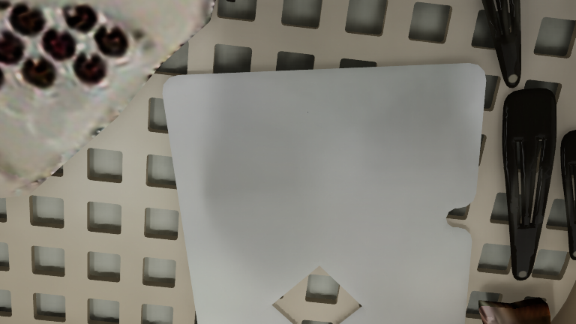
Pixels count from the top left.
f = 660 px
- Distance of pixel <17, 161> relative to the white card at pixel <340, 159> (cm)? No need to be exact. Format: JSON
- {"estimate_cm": 8}
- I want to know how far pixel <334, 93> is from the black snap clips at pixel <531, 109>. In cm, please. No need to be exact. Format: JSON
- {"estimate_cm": 4}
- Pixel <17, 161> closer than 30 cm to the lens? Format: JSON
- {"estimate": true}
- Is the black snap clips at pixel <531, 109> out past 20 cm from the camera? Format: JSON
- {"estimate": false}
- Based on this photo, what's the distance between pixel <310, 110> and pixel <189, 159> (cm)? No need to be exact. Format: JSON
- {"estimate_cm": 3}
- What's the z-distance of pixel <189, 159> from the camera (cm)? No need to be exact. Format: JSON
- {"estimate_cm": 15}
